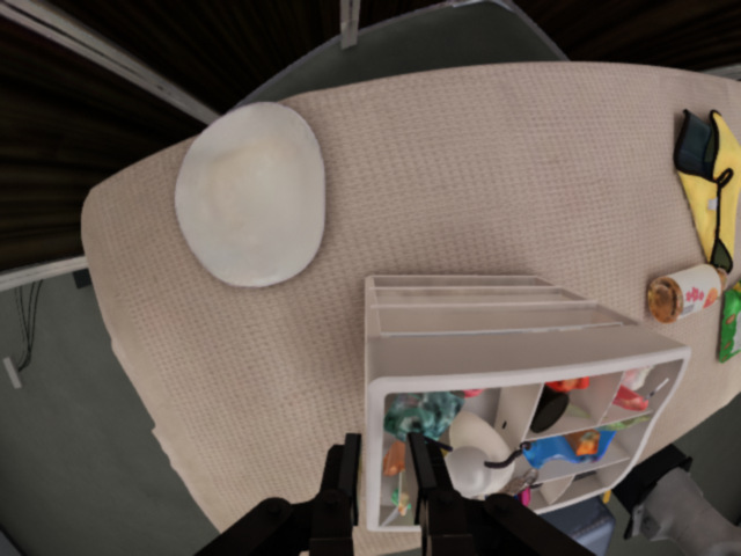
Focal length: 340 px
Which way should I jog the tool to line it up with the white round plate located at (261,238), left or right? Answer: left
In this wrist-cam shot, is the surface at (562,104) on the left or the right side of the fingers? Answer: right
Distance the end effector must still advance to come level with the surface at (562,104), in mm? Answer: 264
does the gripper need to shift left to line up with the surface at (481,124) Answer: no
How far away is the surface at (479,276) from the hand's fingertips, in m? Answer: 0.282
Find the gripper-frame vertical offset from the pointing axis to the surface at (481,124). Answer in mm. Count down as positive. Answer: -208
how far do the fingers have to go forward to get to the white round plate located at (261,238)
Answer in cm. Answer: 25.3
